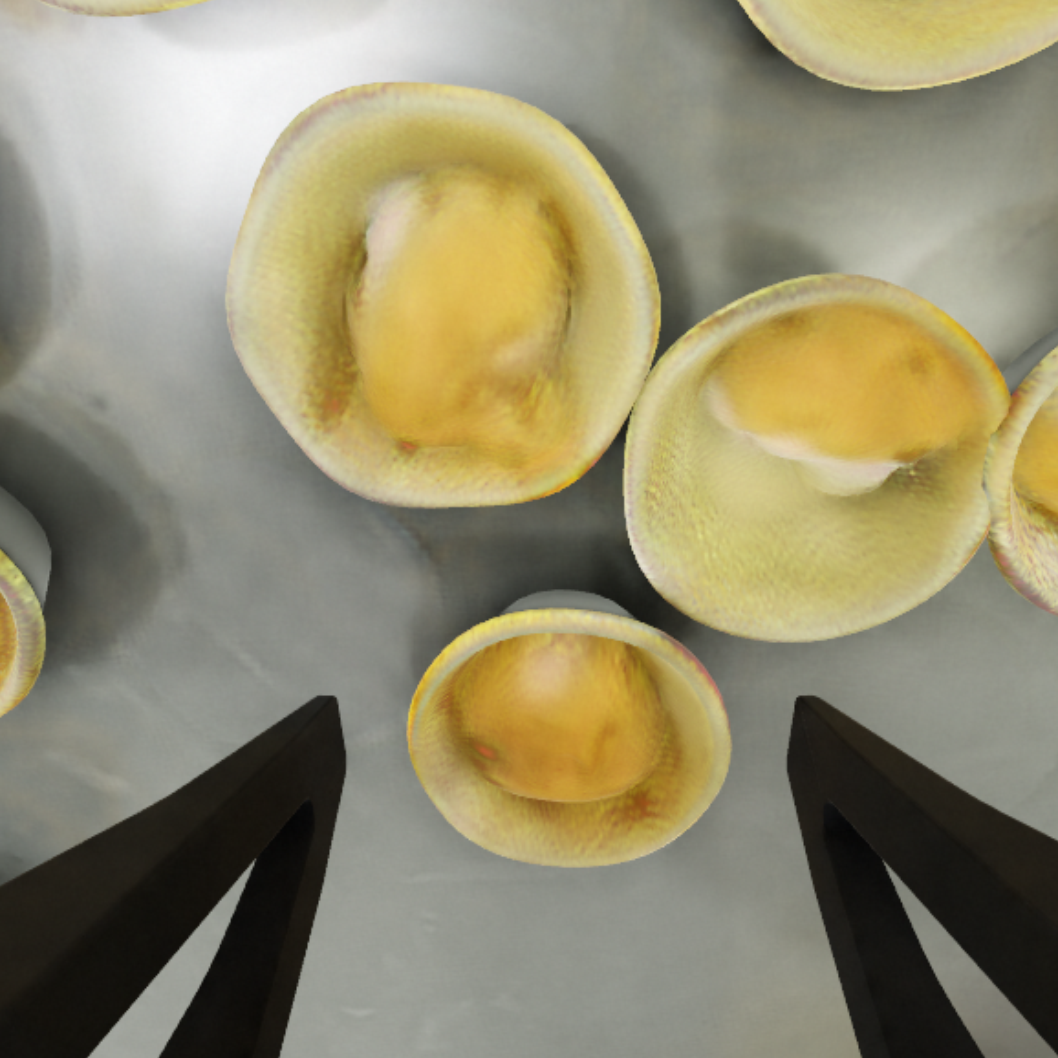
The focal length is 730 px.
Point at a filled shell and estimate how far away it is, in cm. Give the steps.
Pixel: (798, 410)
Edge pixels: (782, 642), (842, 272)
Span in pixels = sqrt((842 - 782)**2 + (642 - 272)**2) = 375 px
Actual span ~ 5.3 cm
Depth = focal length * actual span / span in pixels = 730 * 5.3 / 375 = 10.3 cm
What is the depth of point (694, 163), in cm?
10.3
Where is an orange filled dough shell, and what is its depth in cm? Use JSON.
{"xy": [495, 723], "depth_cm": 11.9}
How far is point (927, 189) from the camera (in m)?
0.104
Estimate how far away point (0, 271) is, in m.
0.110
